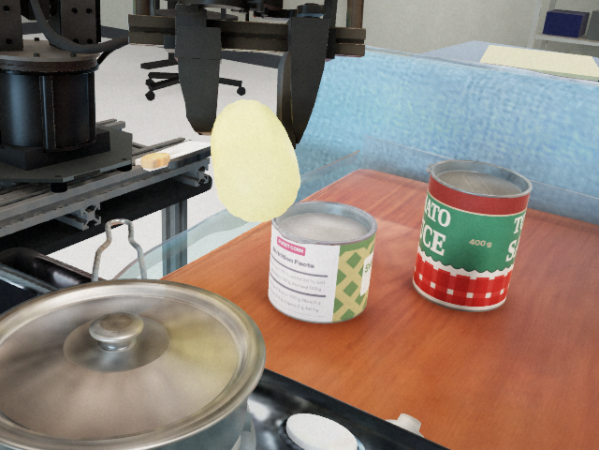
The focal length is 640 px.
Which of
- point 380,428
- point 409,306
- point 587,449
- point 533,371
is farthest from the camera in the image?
point 409,306

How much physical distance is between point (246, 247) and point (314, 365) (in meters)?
0.15

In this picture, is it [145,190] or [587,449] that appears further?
[145,190]

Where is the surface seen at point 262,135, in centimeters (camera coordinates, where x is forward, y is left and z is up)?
(22.7, 1.3, 3.2)

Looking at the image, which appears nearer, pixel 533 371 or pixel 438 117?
pixel 533 371

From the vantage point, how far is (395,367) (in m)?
0.35

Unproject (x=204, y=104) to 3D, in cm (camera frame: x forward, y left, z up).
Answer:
(26.4, 3.9, 5.0)

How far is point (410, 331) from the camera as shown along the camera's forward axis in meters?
0.39

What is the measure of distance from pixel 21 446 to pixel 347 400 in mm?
185

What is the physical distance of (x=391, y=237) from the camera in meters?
0.51

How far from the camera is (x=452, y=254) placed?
1.312 feet

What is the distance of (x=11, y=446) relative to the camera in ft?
0.56

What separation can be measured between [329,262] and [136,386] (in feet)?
0.62

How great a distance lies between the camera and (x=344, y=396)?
0.33 meters

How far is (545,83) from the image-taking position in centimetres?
57.4

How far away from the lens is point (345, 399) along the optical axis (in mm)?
325

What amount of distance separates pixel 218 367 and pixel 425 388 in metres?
0.16
